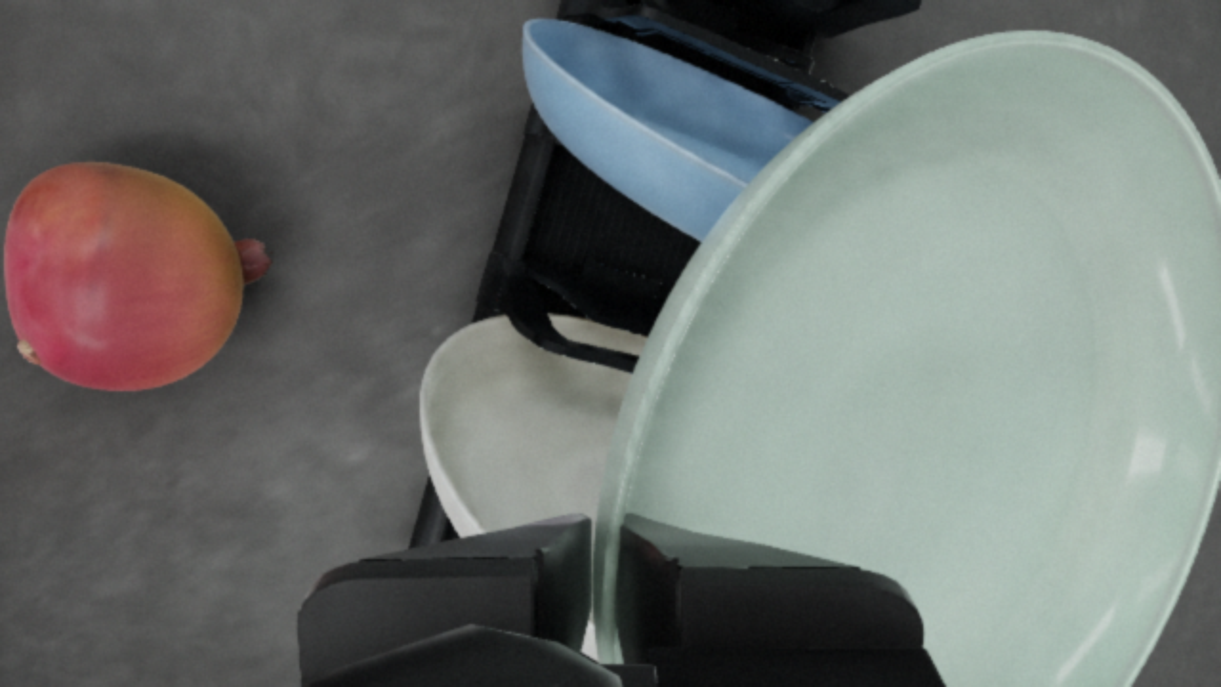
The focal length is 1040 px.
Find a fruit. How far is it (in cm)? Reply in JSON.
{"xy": [142, 250], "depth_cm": 32.5}
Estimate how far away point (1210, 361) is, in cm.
27.6
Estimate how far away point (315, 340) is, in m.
0.423
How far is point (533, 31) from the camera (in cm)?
36.5
